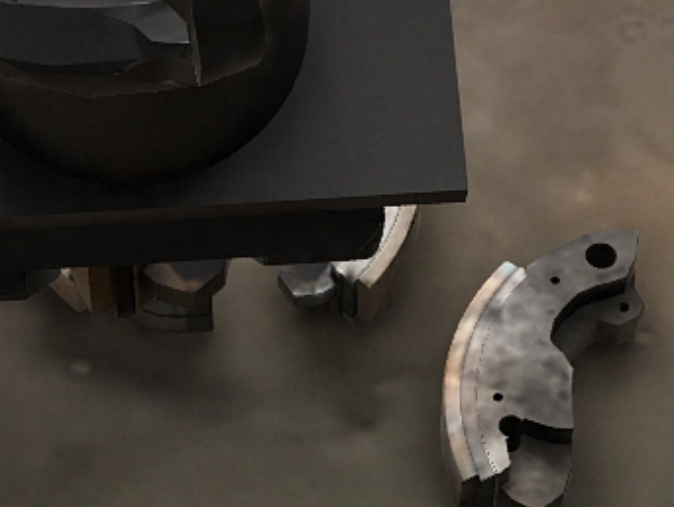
At what distance from the camera does the spot at pixel 635,374 appear? Use a full sentence.
In this image, the depth of the spot at pixel 635,374 is roughly 72.3 cm.
Please tell me whether the spot at pixel 101,63 or the spot at pixel 340,91 is farther from the camera. Use a full sentence.
For the spot at pixel 101,63 versus the spot at pixel 340,91, the deeper object is the spot at pixel 340,91.
the depth at the spot at pixel 338,203? Use a full sentence.
In camera coordinates, the spot at pixel 338,203 has a depth of 43.0 cm.
quick q: the spot at pixel 63,65 farther from cam than the spot at pixel 535,337? Answer yes or no.
no
What's the distance to the spot at pixel 181,378 from the camera position? Use a full sentence.
The image puts the spot at pixel 181,378 at a depth of 72.1 cm.
Tell me how far it is between the spot at pixel 181,378 and the spot at pixel 101,63. Use a full sentence.
The actual distance between the spot at pixel 181,378 and the spot at pixel 101,63 is close to 36.9 cm.
Estimate, in the real 3D scene, the distance from the spot at pixel 340,91 to the spot at pixel 338,203. Use a full sentence.
The direct distance between the spot at pixel 340,91 and the spot at pixel 338,203 works out to 1.8 cm.
